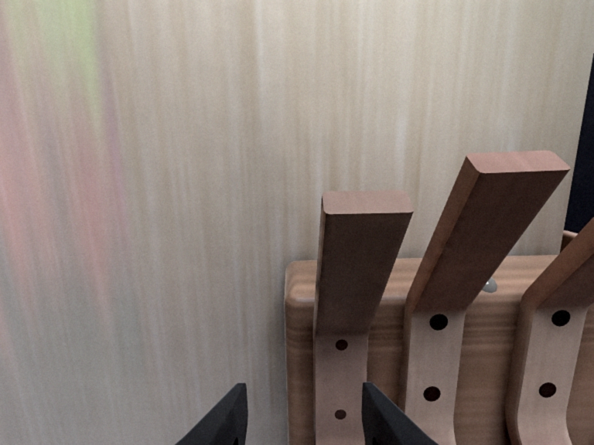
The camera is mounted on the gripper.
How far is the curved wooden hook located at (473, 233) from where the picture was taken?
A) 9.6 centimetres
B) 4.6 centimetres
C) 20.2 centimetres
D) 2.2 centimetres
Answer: A)
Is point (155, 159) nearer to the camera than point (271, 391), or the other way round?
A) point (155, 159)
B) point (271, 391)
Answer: A)
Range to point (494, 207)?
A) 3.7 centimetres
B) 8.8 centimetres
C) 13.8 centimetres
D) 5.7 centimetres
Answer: B)
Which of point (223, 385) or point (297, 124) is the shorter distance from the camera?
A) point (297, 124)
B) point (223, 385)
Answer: A)
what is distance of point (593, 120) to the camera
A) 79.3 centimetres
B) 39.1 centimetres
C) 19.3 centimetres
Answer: B)
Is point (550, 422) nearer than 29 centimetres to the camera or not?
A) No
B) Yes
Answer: B)
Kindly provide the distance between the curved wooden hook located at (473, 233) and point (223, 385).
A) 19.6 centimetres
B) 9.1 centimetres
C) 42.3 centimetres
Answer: A)
